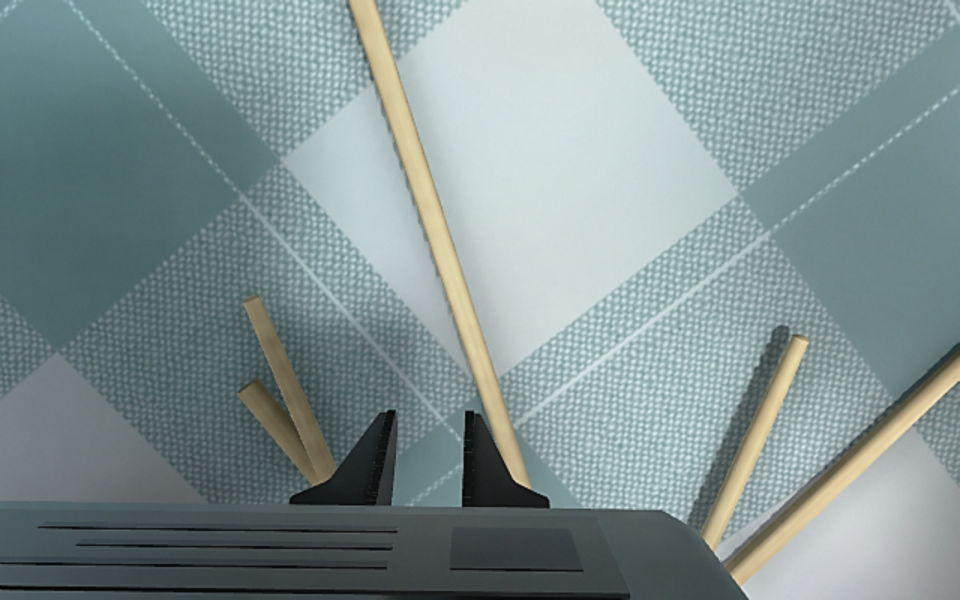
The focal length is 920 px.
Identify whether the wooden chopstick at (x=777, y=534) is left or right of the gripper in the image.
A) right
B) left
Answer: A) right
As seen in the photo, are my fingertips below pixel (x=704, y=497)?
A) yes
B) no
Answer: B) no
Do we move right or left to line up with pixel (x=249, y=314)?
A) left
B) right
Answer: A) left
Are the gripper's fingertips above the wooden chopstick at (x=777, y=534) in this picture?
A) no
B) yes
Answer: B) yes
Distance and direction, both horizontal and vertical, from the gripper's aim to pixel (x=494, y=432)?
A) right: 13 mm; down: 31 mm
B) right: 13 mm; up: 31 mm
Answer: A) right: 13 mm; down: 31 mm
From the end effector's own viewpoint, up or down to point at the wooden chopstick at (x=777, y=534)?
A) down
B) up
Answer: A) down
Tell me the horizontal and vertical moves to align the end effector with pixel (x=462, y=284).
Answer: right: 5 mm; up: 6 mm
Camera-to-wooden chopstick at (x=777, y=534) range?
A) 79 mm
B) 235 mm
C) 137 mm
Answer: B) 235 mm
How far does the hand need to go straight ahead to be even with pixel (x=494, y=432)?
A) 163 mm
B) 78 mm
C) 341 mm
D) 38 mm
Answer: D) 38 mm
